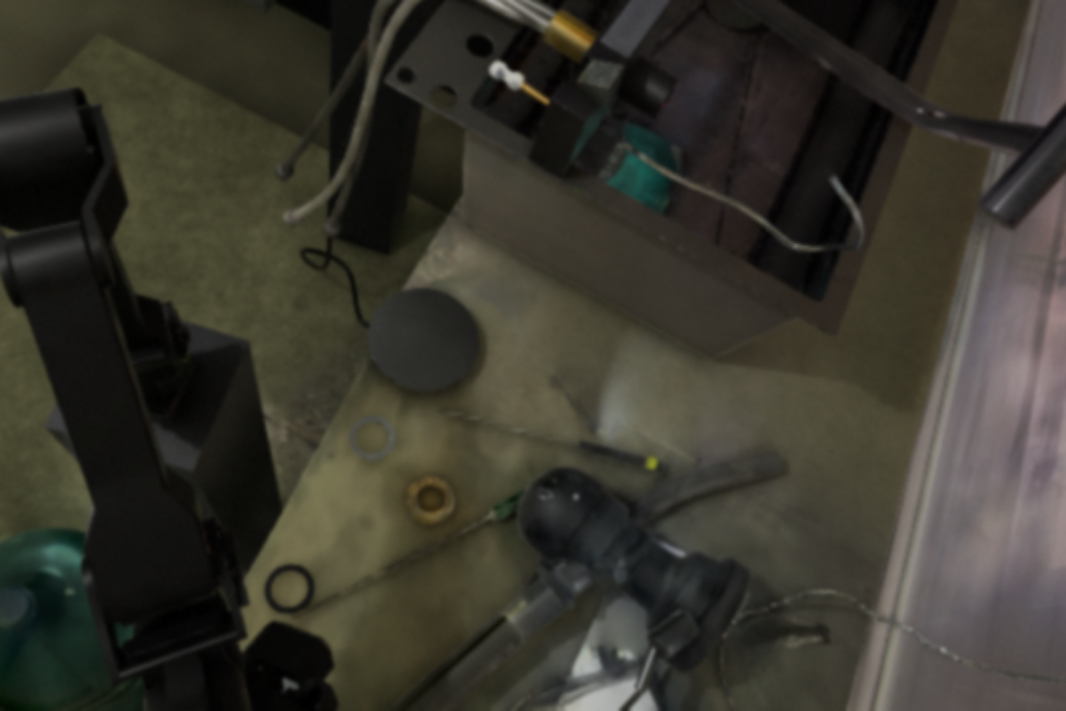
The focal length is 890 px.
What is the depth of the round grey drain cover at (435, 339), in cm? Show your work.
Actual span ~ 11.3 cm
Opposite edges: (367, 339), (479, 339)
Span in pixels = 479 - 367 = 112 px
Depth = focal length * actual span / span in pixels = 890 * 11.3 / 112 = 89.8 cm
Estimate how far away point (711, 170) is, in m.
1.084
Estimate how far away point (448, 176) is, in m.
2.154
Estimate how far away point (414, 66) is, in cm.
79.1
